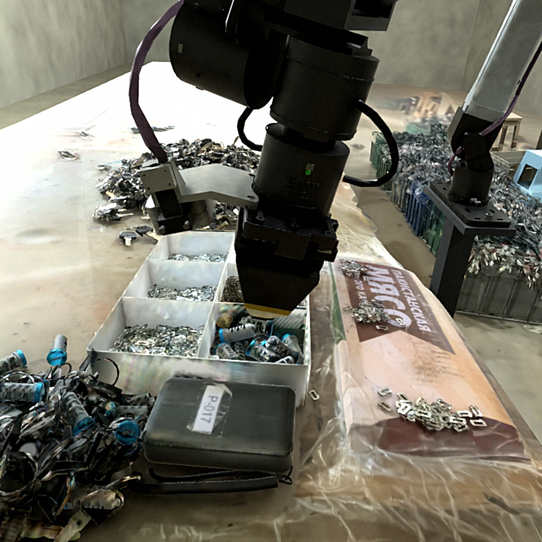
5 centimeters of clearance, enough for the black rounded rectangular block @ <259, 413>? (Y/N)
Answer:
N
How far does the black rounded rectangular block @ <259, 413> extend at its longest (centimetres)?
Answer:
10.2 centimeters
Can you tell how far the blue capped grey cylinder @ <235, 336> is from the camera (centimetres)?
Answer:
41.5 centimeters
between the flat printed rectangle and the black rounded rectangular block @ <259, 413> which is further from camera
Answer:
the flat printed rectangle
